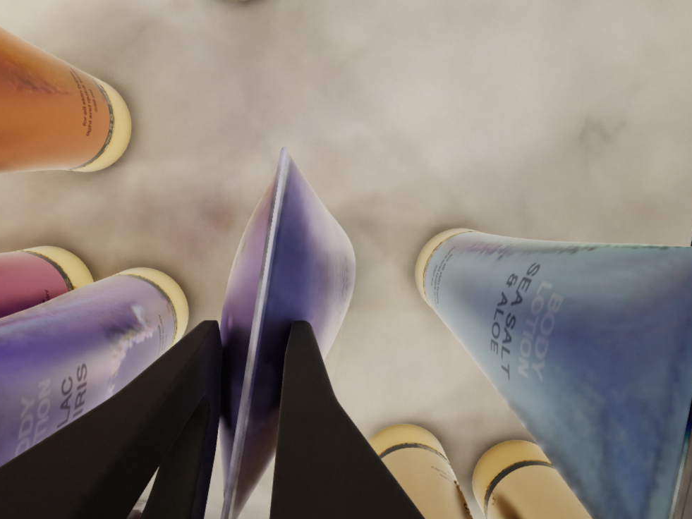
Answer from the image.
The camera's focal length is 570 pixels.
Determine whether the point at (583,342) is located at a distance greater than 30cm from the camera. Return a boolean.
False
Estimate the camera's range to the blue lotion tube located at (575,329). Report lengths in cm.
Looks like 14.6cm.
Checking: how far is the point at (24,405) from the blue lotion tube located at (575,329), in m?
I get 0.146m.
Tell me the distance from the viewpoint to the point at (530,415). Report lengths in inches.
The depth is 6.5in.
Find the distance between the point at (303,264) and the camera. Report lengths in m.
0.114m.
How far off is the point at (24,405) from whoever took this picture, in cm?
That's 15.3cm.
